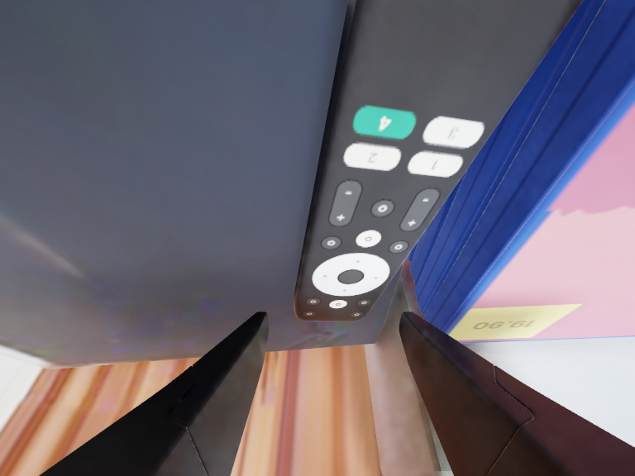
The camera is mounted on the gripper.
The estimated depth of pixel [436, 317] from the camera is 4 in.
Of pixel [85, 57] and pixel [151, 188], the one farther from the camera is pixel [151, 188].
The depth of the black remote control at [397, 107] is 2 in.
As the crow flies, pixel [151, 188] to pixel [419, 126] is 3 in.
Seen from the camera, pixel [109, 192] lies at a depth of 3 in.
